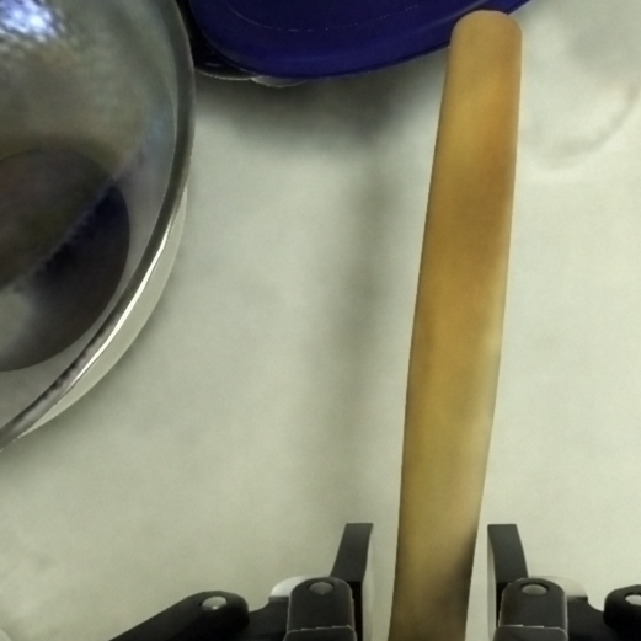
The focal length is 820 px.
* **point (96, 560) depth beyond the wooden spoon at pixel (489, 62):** 4.5 in
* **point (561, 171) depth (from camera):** 13.3 in
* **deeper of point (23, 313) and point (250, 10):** Point (23, 313)
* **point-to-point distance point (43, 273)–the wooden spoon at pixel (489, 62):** 9.7 in
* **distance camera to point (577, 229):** 12.9 in
